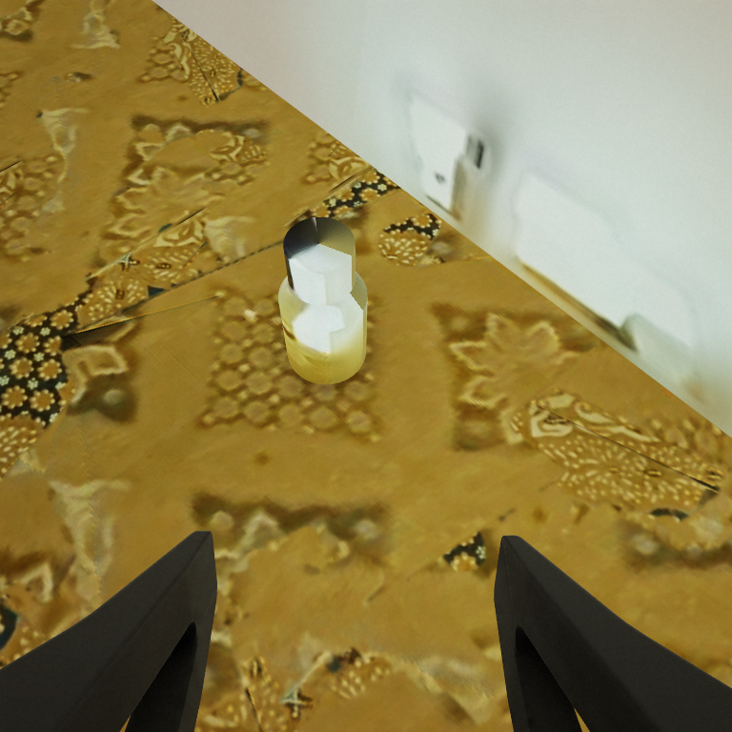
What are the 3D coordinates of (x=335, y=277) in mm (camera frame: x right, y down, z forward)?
(-10, -29, 215)

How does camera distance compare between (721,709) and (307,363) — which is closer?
(721,709)

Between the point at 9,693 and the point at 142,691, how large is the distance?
0.062ft

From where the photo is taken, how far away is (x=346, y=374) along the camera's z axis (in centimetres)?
26.2

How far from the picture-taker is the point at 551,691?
97 mm

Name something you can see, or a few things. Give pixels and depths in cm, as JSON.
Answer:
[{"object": "small bottle", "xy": [329, 336], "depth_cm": 23.5}]

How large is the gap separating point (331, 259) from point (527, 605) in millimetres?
141

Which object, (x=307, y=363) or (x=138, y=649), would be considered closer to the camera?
(x=138, y=649)

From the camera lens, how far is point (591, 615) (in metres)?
0.08

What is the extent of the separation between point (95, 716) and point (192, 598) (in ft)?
0.10

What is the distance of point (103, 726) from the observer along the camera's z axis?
67mm

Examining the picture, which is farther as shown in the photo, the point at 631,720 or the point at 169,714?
the point at 169,714

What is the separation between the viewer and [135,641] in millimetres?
75

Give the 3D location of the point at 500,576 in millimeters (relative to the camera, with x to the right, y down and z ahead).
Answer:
(23, 36, 111)

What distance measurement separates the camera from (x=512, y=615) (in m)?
0.10

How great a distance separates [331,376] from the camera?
0.26 meters

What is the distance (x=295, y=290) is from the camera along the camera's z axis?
22.4 cm
